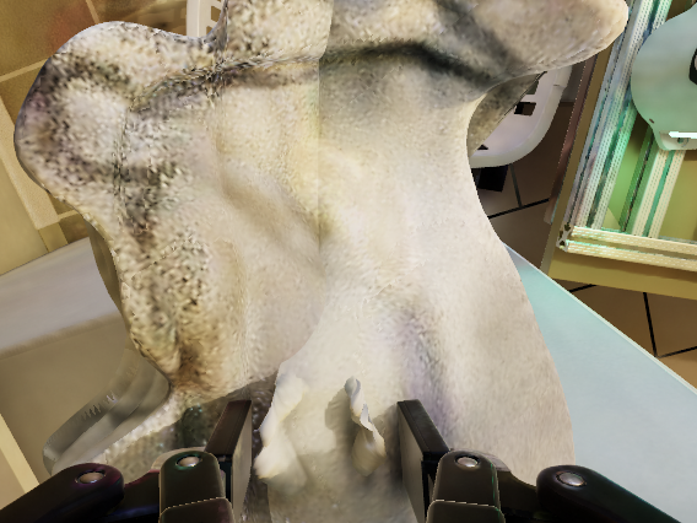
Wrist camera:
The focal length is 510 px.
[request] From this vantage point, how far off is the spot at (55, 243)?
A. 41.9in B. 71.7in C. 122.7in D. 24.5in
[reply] A
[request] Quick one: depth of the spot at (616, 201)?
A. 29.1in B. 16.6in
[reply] A
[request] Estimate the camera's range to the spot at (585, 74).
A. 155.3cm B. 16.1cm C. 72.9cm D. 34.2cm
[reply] C
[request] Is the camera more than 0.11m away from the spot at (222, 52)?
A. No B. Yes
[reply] B
